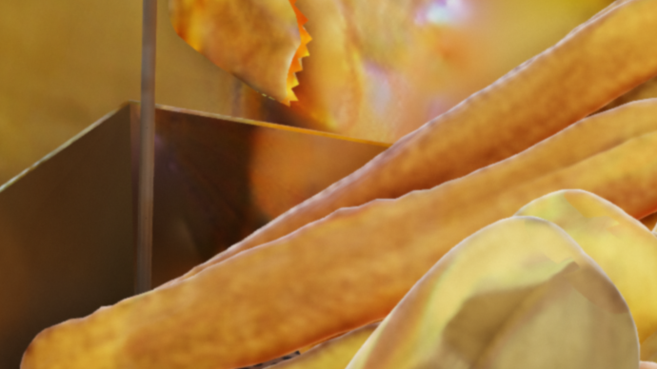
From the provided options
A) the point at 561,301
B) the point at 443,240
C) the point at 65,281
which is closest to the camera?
the point at 561,301

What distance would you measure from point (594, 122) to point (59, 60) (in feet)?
0.871

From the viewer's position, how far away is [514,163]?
84.3cm

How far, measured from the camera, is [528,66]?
87.4cm

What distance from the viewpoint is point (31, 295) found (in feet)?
3.006

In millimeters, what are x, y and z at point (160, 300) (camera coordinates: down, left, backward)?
(41, 59, -870)

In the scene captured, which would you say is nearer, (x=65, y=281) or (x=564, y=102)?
(x=564, y=102)

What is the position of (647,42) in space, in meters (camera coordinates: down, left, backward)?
(-0.049, -0.109, -0.851)

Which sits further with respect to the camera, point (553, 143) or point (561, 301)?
point (553, 143)

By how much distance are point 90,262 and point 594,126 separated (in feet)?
0.731

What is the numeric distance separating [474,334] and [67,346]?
48.0 centimetres

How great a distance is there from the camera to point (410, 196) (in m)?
0.856

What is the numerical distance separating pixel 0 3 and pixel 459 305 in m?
0.624

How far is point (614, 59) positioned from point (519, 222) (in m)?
0.443

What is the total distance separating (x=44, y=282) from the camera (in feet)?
3.030

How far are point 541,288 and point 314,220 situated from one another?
1.571 ft

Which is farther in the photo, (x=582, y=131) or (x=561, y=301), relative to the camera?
(x=582, y=131)

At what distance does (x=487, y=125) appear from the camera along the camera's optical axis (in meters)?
0.869

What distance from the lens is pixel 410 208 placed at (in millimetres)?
850

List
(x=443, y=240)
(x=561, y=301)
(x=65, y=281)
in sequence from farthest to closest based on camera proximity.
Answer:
1. (x=65, y=281)
2. (x=443, y=240)
3. (x=561, y=301)

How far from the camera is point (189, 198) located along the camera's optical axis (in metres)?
0.969

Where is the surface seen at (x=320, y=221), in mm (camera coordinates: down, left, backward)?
(13, 3, -865)

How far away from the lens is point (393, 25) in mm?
941
